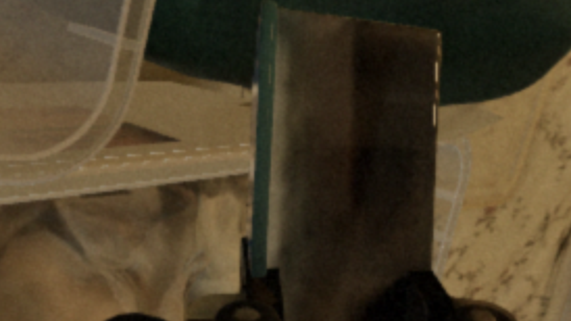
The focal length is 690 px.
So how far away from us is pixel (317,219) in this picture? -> 14.7 centimetres, roughly.
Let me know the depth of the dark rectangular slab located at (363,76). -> That's 14.9 centimetres.
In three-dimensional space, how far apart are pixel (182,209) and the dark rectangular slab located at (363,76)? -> Roughly 33.0 centimetres in a straight line.
